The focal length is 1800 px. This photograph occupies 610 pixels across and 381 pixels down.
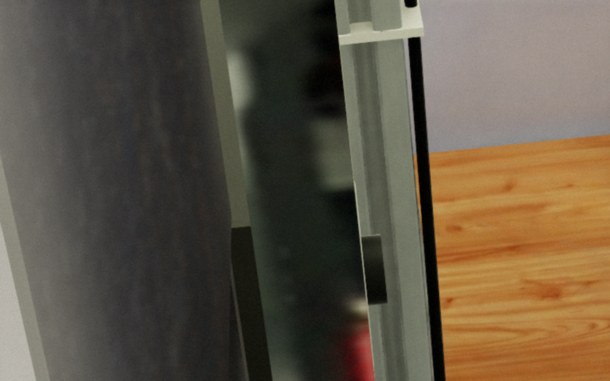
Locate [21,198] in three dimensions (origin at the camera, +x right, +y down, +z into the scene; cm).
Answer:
(-11.9, 0.3, 75.3)

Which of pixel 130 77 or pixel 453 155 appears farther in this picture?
pixel 453 155

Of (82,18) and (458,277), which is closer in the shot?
(82,18)

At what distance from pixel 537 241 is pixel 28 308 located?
1.01 metres

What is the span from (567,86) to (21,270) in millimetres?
1196

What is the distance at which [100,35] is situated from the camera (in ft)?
3.44

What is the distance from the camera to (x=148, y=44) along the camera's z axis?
4.274 ft

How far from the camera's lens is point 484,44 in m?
1.84

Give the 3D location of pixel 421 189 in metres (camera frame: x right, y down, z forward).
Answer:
(0.046, 0.000, 0.705)

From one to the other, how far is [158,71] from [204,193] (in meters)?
0.30

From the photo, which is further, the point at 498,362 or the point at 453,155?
the point at 453,155

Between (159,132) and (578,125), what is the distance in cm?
70.4

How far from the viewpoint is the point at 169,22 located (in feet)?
4.84

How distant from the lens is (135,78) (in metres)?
1.20

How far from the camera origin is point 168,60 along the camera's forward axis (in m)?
1.44

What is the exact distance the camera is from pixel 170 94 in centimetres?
141.9

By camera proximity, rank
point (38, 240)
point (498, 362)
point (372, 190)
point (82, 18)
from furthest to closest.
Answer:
point (498, 362) > point (82, 18) > point (38, 240) > point (372, 190)

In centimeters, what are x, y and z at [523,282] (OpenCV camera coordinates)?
(20.1, 8.4, 164.9)

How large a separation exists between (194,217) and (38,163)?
2.356 feet

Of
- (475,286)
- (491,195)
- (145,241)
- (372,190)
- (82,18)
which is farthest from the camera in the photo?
(491,195)

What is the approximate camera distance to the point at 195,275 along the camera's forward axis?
1.47 metres

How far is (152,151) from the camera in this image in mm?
1257

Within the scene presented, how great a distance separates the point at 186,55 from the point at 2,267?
0.34 metres
